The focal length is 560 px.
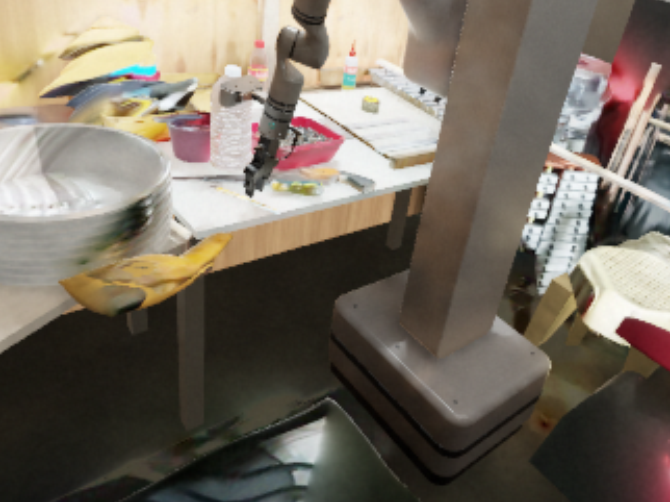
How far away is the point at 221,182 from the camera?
1.276 metres

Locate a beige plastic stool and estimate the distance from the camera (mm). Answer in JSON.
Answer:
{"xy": [621, 280], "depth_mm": 1472}

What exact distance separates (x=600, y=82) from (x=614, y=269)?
3.386 feet

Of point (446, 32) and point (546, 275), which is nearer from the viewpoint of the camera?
point (446, 32)

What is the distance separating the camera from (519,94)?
105.9 cm

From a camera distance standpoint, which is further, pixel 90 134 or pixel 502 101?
pixel 90 134

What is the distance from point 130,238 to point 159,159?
0.193 metres

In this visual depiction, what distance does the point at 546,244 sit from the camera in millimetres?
2159

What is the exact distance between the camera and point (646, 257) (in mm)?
1586

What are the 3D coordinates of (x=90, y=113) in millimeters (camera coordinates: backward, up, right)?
(-1350, 314, -547)

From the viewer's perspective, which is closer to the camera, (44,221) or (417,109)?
(44,221)

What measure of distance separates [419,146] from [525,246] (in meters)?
0.860

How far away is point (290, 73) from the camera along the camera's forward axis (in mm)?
1017

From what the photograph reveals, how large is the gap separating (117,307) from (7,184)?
1.402 ft

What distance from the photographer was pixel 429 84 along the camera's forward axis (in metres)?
1.213

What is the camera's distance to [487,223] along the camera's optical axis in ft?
4.081

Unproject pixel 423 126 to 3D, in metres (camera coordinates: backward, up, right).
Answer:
(-1.703, 0.385, 0.275)

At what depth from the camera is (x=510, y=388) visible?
1.397 m
